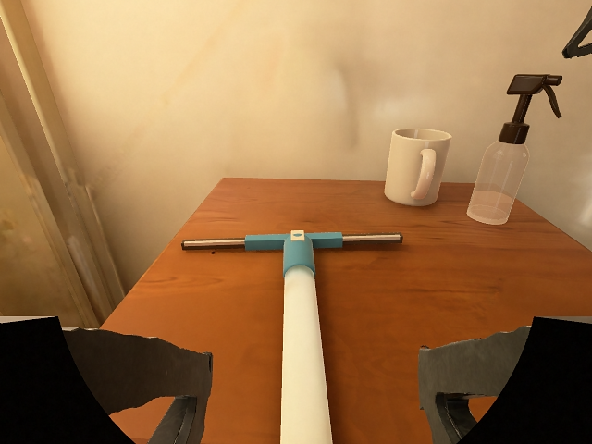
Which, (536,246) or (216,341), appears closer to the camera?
(216,341)

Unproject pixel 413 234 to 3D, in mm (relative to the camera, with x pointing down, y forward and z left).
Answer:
(16, 386, -149)

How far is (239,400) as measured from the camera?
19.7 cm

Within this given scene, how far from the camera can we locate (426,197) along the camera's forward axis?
450 millimetres

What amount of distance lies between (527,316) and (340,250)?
0.180m

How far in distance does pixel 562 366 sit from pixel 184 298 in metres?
0.299

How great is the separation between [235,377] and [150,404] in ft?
0.179

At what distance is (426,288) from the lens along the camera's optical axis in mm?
295

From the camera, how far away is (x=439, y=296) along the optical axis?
0.285 metres

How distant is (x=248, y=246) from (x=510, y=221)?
0.354 meters

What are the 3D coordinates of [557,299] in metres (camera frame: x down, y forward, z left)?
(0.071, 0.281, -0.241)

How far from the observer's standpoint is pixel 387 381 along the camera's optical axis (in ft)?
0.687

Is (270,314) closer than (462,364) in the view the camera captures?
No

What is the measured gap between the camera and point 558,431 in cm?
1.3

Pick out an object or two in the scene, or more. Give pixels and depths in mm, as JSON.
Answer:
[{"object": "white coffee mug", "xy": [408, 179], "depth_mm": 441}, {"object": "clear spray bottle", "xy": [494, 166], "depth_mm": 381}]

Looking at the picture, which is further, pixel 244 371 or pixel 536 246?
pixel 536 246

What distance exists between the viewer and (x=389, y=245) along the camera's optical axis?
0.362 metres

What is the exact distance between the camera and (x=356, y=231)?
392 millimetres
